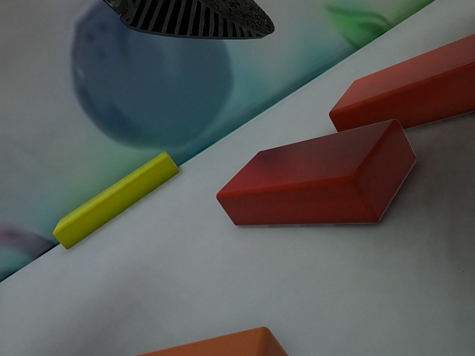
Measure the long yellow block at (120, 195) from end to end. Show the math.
Actual size ≈ 9.1 cm
Opposite edges: (57, 239), (172, 160)
Size in the image = √((172 − 57)² + (239 − 160)²) = 140 px
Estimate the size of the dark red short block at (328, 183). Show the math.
Actual size ≈ 6.4 cm
Opposite edges: (224, 209), (414, 163)
Size in the image = √((414 − 224)² + (209 − 163)²) = 195 px
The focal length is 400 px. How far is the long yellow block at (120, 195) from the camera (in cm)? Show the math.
Depth = focal length × actual size / size in the image = 400 × 9.1 / 140 = 26.0 cm
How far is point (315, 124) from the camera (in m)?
0.202
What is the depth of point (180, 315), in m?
0.121
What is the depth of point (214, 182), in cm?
21.4
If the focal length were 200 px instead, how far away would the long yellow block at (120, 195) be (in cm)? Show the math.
Depth = focal length × actual size / size in the image = 200 × 9.1 / 140 = 13.0 cm
